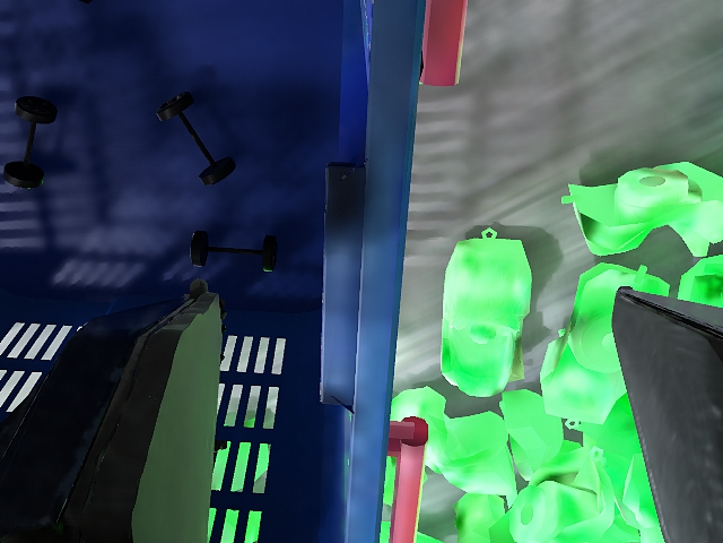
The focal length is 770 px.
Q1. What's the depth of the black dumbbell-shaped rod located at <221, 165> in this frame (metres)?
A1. Roughly 0.248 metres.

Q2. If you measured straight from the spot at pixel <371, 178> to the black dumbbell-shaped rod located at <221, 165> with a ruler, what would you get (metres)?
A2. I'd say 0.156 metres.

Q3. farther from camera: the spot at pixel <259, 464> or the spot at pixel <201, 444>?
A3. The spot at pixel <259, 464> lies farther out.

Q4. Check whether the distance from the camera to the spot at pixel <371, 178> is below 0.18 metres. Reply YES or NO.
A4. YES.

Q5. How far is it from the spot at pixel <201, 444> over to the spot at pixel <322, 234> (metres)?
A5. roughly 0.186 metres

